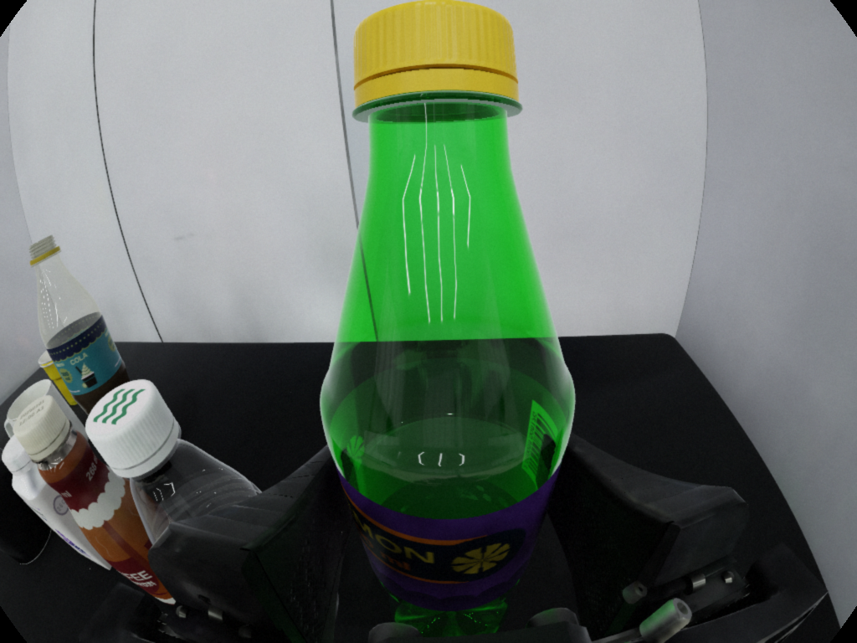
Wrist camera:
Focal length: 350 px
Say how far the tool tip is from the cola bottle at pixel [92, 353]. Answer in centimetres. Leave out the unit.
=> 28.4
